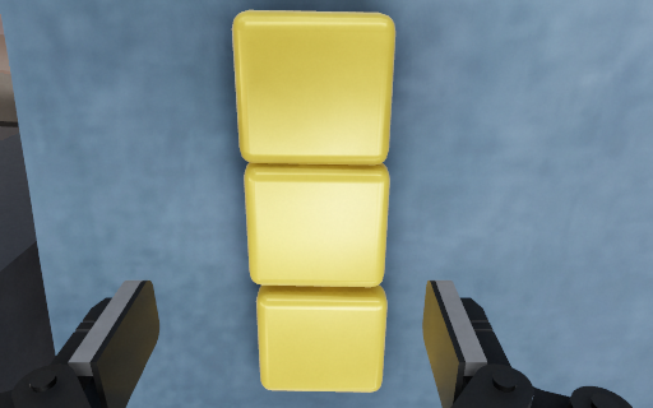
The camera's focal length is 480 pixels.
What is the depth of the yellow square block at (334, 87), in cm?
20.0
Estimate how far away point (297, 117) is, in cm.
20.5
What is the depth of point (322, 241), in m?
0.228
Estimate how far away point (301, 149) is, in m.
0.210
